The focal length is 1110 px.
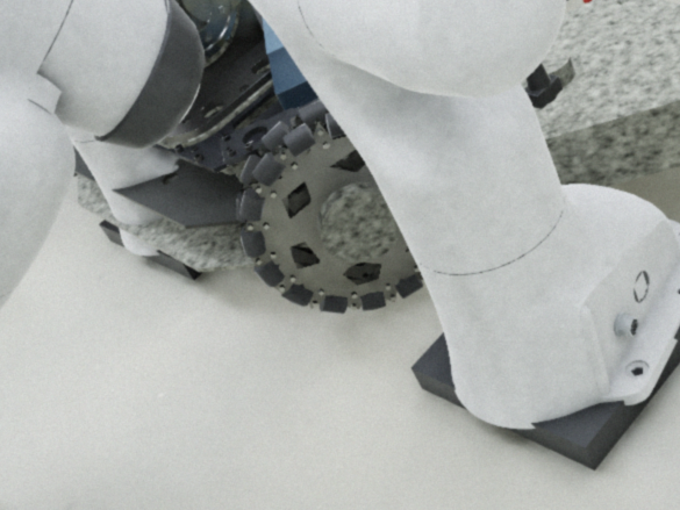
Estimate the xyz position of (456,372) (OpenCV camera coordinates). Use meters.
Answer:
(0.085, 0.086, 0.812)

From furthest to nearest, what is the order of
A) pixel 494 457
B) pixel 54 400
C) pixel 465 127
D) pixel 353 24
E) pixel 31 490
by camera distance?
pixel 54 400
pixel 31 490
pixel 494 457
pixel 465 127
pixel 353 24

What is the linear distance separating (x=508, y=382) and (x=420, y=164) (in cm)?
18.7

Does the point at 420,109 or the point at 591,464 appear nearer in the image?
the point at 420,109

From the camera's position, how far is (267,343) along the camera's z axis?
3.296ft

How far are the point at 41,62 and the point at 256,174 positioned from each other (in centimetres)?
22.9

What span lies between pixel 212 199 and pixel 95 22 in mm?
351

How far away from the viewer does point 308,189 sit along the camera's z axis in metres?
0.884

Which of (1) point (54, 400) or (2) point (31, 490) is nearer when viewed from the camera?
(2) point (31, 490)

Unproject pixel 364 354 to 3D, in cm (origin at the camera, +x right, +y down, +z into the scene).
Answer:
(2.1, 8.5, 94.2)

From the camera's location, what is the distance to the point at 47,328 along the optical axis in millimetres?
1169

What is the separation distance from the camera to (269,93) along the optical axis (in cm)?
106.0

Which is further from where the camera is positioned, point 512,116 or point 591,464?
point 591,464

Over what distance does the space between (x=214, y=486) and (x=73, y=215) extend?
53.4 cm

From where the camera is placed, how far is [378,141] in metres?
0.681

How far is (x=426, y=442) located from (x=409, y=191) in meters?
0.246

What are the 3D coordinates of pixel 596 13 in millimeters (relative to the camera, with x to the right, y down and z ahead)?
(223, -210, 961)

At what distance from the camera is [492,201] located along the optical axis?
675 mm

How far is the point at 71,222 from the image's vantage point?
1316mm

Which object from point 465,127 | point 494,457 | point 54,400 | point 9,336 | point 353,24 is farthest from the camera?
point 9,336

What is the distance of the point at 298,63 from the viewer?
683 mm

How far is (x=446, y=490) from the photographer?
80.0 cm

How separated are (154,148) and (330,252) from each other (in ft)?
0.902
